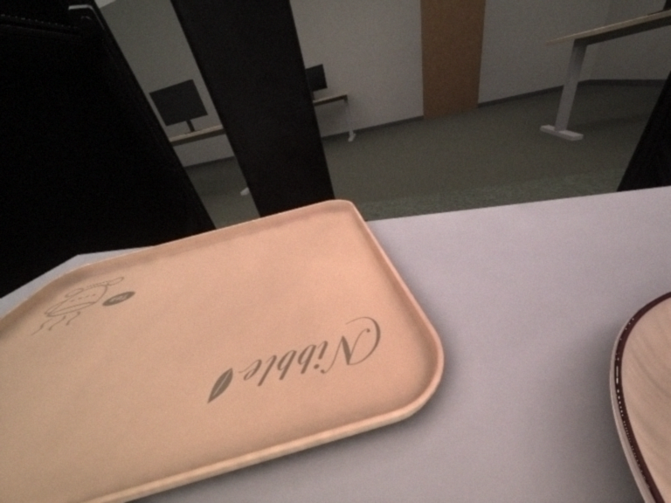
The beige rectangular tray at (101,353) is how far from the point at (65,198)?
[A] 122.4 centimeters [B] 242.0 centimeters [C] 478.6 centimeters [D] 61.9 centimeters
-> A
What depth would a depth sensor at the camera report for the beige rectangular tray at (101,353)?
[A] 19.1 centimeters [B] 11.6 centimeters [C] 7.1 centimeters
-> A
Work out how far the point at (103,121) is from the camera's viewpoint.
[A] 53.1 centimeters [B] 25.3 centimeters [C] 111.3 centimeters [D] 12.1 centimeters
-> C
